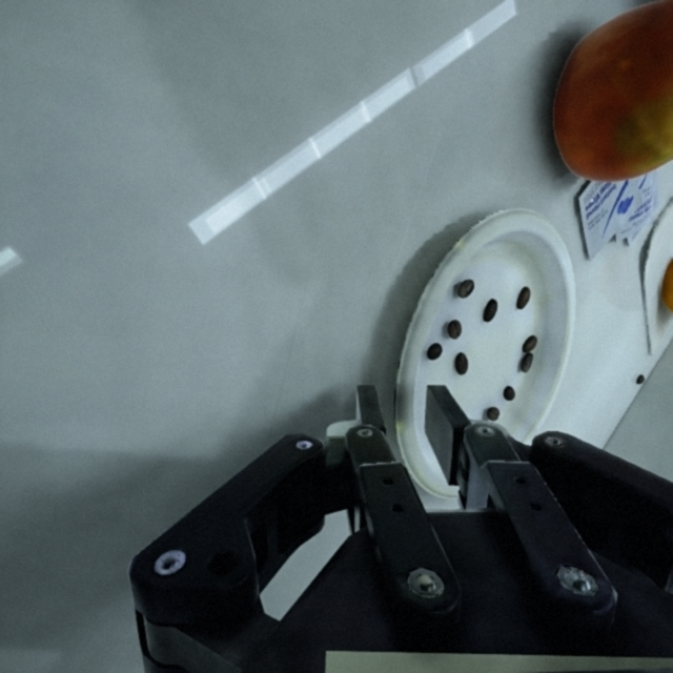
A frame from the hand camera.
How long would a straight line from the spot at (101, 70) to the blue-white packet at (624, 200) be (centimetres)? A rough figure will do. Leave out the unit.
30
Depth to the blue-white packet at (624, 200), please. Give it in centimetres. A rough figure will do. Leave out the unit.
27
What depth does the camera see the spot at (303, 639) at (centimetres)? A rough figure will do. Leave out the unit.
7
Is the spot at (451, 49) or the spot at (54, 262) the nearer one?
spot at (54, 262)
